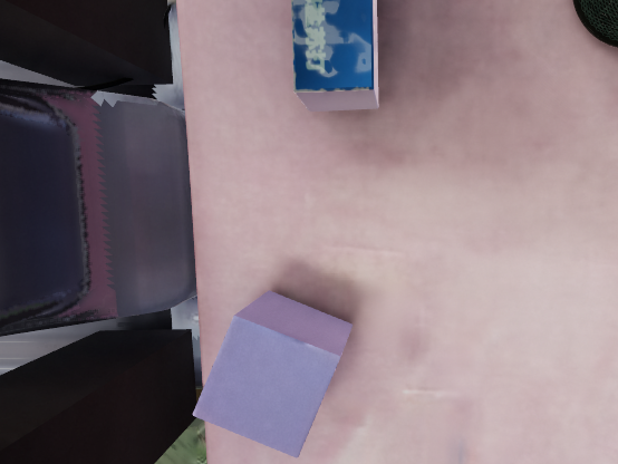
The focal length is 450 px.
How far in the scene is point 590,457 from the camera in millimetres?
302

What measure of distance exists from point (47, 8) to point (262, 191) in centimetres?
29.9

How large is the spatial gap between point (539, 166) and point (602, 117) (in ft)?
0.184

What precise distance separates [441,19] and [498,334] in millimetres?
230

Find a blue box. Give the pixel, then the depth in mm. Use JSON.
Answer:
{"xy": [320, 76], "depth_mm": 254}

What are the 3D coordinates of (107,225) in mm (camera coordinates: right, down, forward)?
(-209, -5, 544)

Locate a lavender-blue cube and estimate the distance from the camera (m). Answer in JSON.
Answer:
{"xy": [279, 405], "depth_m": 0.274}

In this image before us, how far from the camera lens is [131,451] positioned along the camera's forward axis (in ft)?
1.864

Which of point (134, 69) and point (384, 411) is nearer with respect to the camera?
point (384, 411)

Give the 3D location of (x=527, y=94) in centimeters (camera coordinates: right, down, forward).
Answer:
(15.6, -9.8, 29.3)

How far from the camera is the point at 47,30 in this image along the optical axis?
0.500 metres

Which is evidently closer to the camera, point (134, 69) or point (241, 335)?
point (241, 335)

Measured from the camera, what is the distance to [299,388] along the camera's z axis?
0.270 m

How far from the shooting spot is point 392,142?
31.6cm

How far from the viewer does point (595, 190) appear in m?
0.288

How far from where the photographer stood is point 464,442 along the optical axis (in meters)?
0.321

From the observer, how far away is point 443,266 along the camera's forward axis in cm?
31.5

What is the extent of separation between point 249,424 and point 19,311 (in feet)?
0.921

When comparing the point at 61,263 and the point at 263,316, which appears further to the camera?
the point at 61,263
